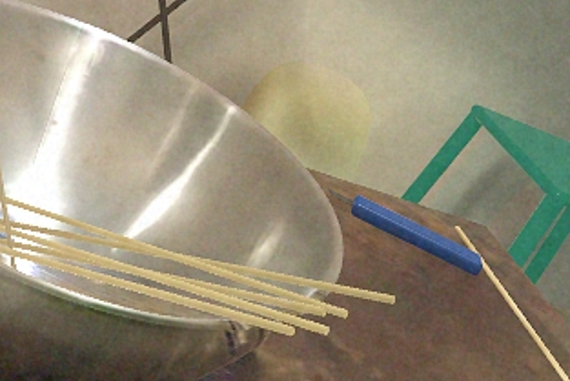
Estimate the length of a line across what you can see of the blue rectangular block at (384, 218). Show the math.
Actual size ≈ 13.0 cm
Edge pixels: (329, 191), (482, 268)
Size in the image = √((482 - 329)² + (268 - 191)²) = 171 px
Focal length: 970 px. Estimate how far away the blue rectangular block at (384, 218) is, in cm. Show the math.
Depth = focal length · actual size / size in the image = 970 · 13.0 / 171 = 73.7 cm
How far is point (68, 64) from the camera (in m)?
0.514
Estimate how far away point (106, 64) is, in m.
0.519
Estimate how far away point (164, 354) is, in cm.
33.9
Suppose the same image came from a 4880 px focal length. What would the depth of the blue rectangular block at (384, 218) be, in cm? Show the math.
Depth = focal length · actual size / size in the image = 4880 · 13.0 / 171 = 371.0 cm
